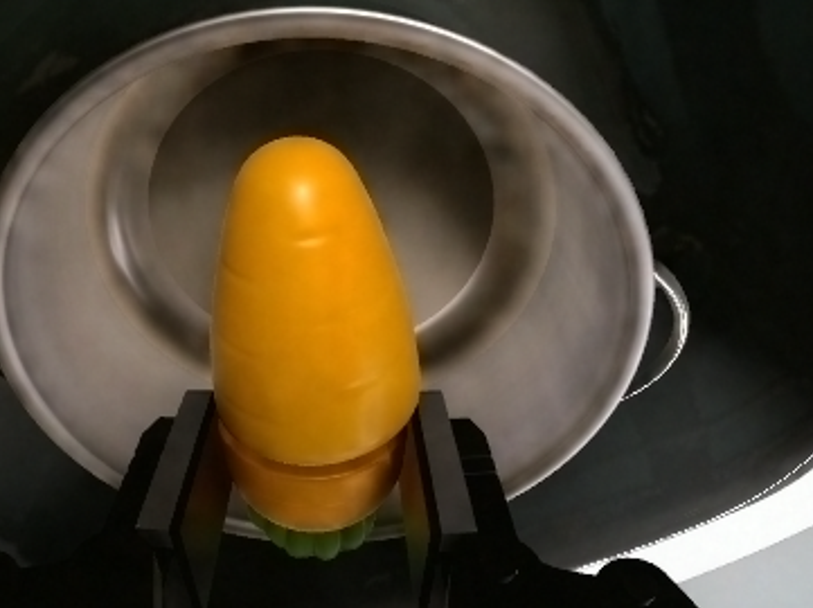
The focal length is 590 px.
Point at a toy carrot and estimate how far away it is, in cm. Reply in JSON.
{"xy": [316, 235], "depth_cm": 7.5}
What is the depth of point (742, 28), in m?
0.074
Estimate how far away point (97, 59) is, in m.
0.110
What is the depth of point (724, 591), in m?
0.150
